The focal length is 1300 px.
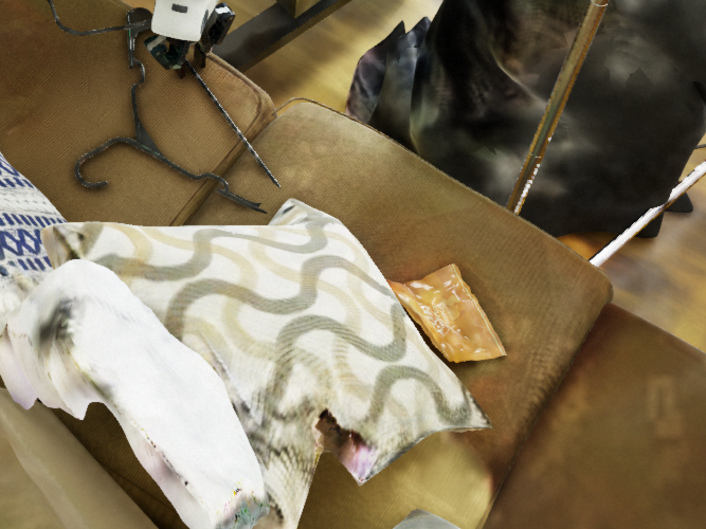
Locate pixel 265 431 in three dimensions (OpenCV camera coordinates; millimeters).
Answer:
(-93, 176, 1370)

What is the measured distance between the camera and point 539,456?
1654mm

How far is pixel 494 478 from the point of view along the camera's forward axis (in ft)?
5.33

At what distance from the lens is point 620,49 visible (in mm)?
1837

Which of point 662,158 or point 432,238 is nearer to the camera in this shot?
point 432,238

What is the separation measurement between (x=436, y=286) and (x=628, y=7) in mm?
453

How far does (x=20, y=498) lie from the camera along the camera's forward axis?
114.7 cm

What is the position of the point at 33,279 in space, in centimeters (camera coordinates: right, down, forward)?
(-36.3, 1.7, 146.2)

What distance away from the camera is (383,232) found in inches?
69.41

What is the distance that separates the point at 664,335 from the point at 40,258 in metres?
0.84

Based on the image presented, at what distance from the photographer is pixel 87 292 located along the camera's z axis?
129.9cm

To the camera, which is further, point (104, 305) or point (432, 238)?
point (432, 238)

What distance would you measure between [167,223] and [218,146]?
5.55 inches

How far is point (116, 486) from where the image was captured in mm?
1511

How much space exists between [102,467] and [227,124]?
0.54 meters

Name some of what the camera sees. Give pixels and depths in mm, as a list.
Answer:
- orange packet [462, 326]: 1690 mm
- black clothes hanger [143, 142]: 1796 mm
- white crumpled cloth [76, 334]: 1269 mm

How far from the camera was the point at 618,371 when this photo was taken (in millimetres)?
1724

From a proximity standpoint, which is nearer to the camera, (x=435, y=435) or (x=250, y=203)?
(x=435, y=435)
